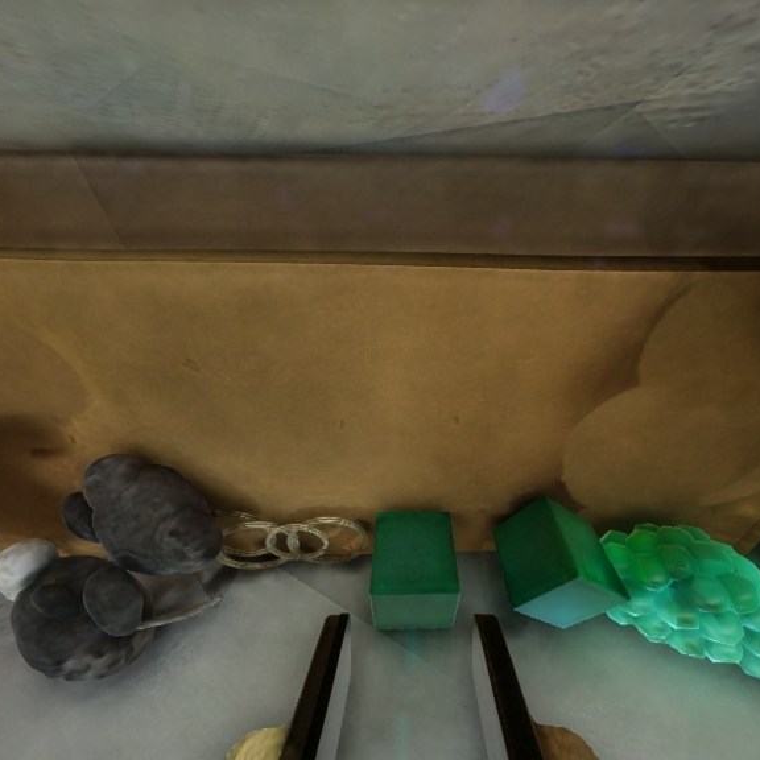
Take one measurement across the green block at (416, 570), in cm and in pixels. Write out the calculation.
True span ≈ 3.0 cm
Opposite edges: (371, 570), (457, 570)
Apparent span = 457 − 371 = 86 px
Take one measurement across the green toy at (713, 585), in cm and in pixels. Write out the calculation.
True span ≈ 4.0 cm
Opposite edges: (679, 651), (733, 550)
Apparent span = √((733 − 679)² + (651 − 550)²) = 115 px
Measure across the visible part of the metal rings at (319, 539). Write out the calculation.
True span ≈ 4.1 cm
Opposite edges: (265, 539), (368, 539)
Apparent span = 368 − 265 = 103 px
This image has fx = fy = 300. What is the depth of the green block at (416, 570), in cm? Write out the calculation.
Distance from the camera = focal length × true span ÷ apparent span = 300 × 3.0 ÷ 86 = 10.5 cm
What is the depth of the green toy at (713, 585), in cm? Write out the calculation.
Distance from the camera = focal length × true span ÷ apparent span = 300 × 4.0 ÷ 115 = 10.4 cm
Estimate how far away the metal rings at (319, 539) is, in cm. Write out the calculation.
Distance from the camera = focal length × true span ÷ apparent span = 300 × 4.1 ÷ 103 = 11.9 cm
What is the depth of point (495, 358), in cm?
8.3
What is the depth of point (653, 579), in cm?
10.1
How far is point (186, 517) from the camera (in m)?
0.10
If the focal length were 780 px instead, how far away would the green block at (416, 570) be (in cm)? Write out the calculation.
Distance from the camera = focal length × true span ÷ apparent span = 780 × 3.0 ÷ 86 = 27.2 cm
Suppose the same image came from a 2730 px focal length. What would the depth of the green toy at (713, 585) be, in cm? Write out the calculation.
Distance from the camera = focal length × true span ÷ apparent span = 2730 × 4.0 ÷ 115 = 95.0 cm
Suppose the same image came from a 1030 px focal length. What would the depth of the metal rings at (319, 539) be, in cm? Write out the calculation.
Distance from the camera = focal length × true span ÷ apparent span = 1030 × 4.1 ÷ 103 = 41.0 cm
